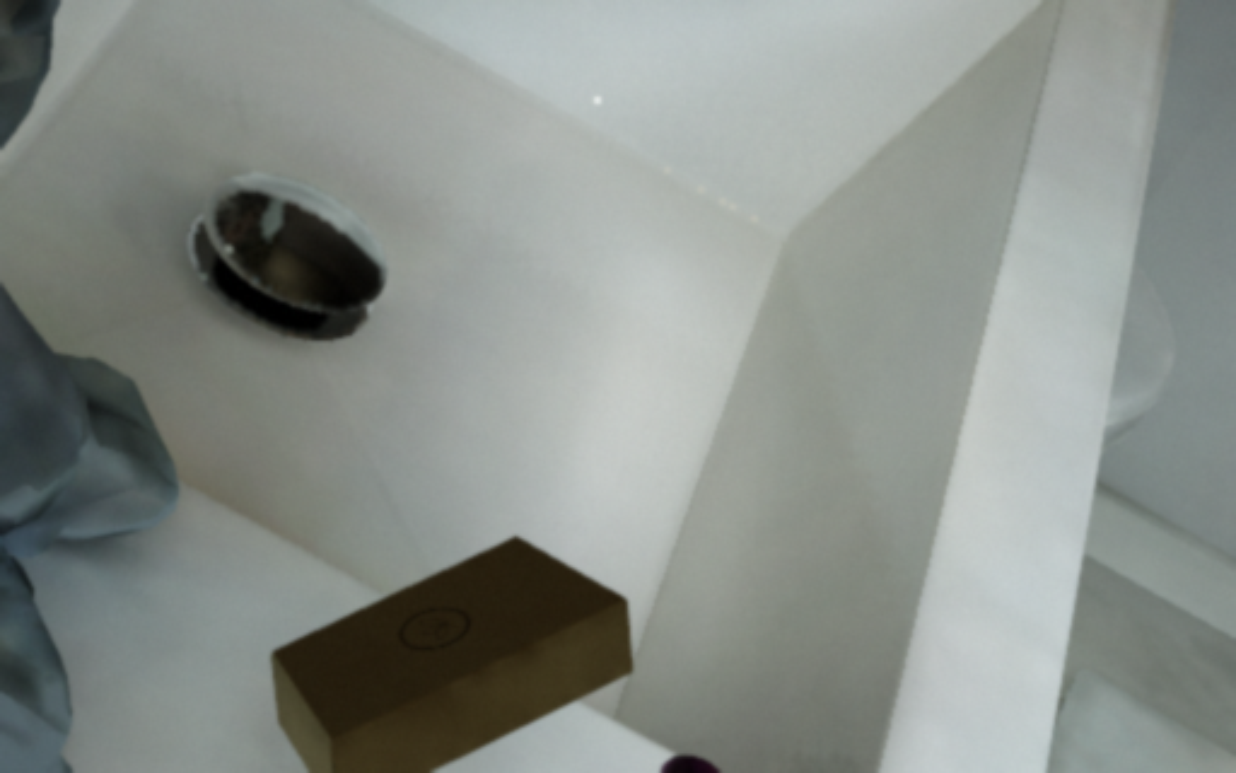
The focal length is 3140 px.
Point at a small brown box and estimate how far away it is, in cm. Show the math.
Pixel: (481, 641)
Opposite edges: (289, 740), (608, 589)
Size in pixels = √((608 - 289)² + (740 - 589)²) = 353 px
Real size ≈ 8.5 cm
Depth = focal length · real size / size in pixels = 3140 · 8.5 / 353 = 75.6 cm
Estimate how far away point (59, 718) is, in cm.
67.5
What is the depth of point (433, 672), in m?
0.735
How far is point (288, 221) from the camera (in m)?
1.106
